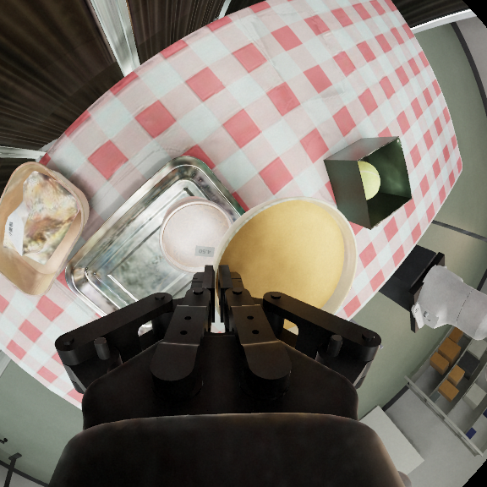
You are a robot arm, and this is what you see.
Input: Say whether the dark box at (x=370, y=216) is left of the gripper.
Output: Nope.
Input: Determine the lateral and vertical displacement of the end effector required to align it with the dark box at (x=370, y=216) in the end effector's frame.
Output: Right: 23.7 cm and up: 2.1 cm.
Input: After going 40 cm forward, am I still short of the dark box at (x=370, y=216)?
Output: Nope.
